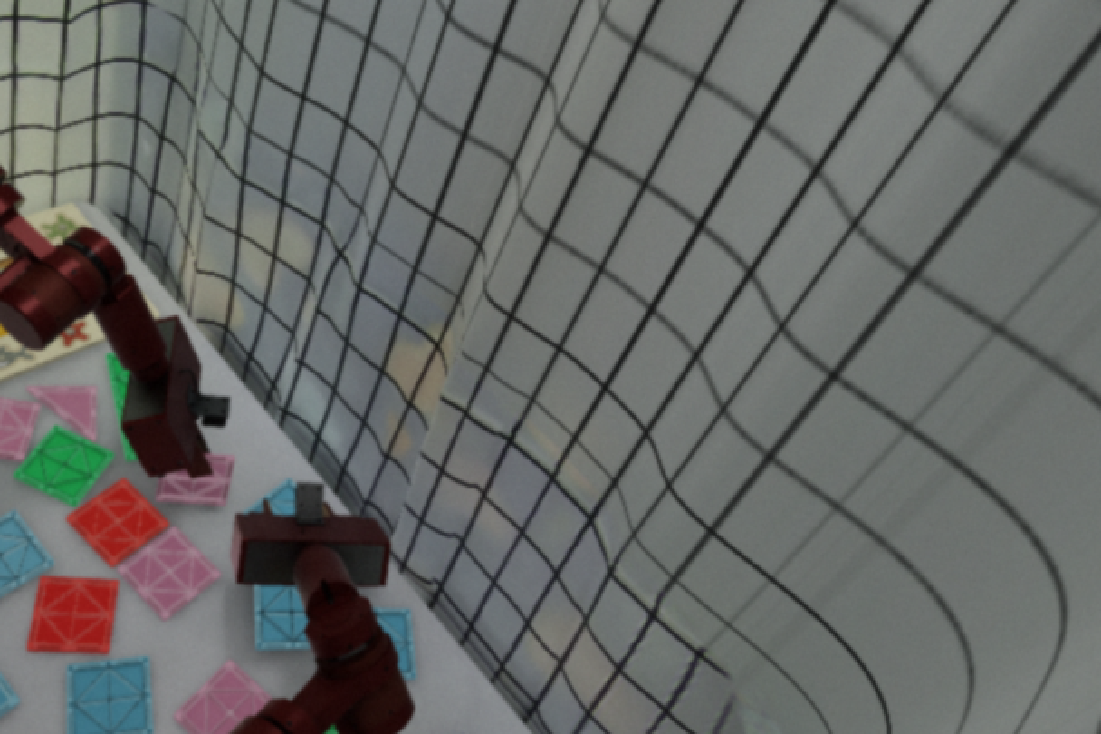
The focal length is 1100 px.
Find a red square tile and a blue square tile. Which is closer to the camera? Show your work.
Red square tile: at (136, 522), depth ≈ 114.7 cm
Blue square tile: at (114, 705), depth ≈ 100.9 cm
Comparison: 100.9 < 114.7
Closer: blue square tile
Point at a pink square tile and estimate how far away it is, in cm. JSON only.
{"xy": [214, 482], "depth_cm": 116.1}
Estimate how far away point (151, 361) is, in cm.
102.6
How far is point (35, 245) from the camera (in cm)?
92.6
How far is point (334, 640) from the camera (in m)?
0.862
